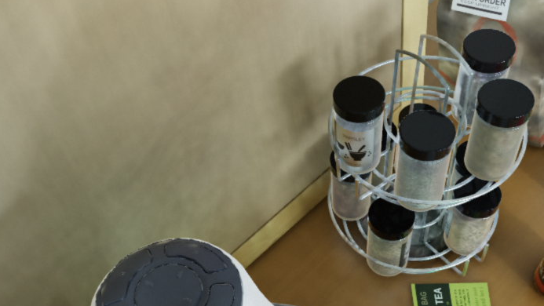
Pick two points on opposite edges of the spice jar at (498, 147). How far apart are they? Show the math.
Physical size ~ 4.2 cm
Opposite edges: (468, 141), (518, 152)
Size in the image = sqrt((518 - 468)**2 + (152 - 141)**2) = 51 px
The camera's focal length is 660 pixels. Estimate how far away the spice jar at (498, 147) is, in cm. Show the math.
Distance = focal length * physical size / size in the image = 660 * 4.2 / 51 = 54.4 cm
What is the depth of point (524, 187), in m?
0.76
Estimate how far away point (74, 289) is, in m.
0.56
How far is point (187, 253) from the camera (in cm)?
32.0
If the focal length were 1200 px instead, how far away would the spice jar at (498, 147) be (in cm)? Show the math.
Distance = focal length * physical size / size in the image = 1200 * 4.2 / 51 = 98.8 cm
